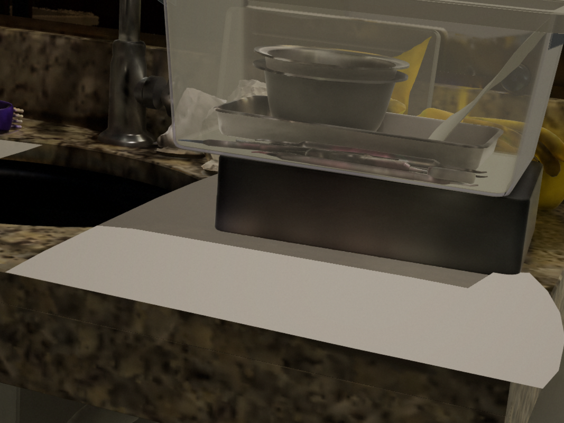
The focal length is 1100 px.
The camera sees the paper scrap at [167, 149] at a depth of 95.7 centimetres.
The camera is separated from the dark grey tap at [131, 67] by 98.2 centimetres.
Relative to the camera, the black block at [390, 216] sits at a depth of 69.8 centimetres.
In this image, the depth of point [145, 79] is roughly 99.0 centimetres.
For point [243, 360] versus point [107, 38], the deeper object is point [107, 38].
